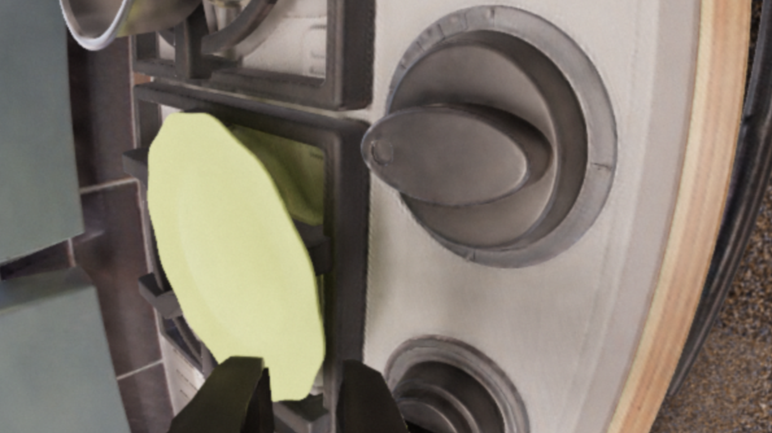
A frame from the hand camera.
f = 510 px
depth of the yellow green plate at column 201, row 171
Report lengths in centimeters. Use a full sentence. Along the camera's viewing axis, the yellow green plate at column 201, row 171 is 15.5 centimeters out.
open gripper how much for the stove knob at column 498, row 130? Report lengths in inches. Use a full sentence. The stove knob at column 498, row 130 has a width of 1.8 inches.
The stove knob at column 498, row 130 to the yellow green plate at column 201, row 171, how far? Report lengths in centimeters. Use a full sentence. The 3D distance between the stove knob at column 498, row 130 and the yellow green plate at column 201, row 171 comes to 10.0 centimeters.
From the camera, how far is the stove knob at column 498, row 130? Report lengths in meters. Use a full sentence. The estimated depth of the stove knob at column 498, row 130 from the camera is 0.085 meters.
